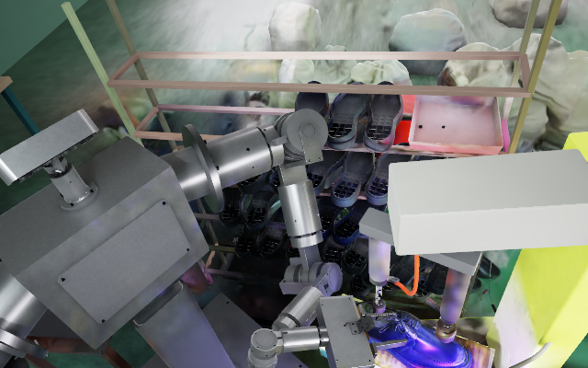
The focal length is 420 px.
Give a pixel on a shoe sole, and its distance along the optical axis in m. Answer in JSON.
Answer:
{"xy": [377, 139], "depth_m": 1.179}

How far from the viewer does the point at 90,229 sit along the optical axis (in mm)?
757

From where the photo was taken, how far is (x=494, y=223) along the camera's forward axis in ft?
2.100

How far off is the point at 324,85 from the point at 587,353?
5.495 ft

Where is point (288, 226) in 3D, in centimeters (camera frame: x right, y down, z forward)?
(-1.4, 11.5, 113.2)

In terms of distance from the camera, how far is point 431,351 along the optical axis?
101.4 cm

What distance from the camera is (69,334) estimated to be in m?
1.657

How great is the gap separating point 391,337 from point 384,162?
0.612 meters

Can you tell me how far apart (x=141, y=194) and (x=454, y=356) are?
0.805 m

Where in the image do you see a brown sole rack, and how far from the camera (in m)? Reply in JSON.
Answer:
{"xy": [522, 57], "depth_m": 1.071}

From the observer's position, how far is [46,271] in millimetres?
727

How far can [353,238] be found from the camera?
1487mm

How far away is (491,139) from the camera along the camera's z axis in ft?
3.797

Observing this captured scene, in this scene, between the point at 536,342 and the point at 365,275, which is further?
the point at 365,275

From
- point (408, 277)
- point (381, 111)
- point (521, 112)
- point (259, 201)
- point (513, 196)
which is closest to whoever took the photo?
point (513, 196)

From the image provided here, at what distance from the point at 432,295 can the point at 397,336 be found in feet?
3.743

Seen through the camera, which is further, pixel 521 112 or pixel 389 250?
pixel 521 112

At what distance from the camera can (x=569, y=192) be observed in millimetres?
624

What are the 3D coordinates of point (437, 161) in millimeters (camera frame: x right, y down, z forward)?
(241, -38, 705)
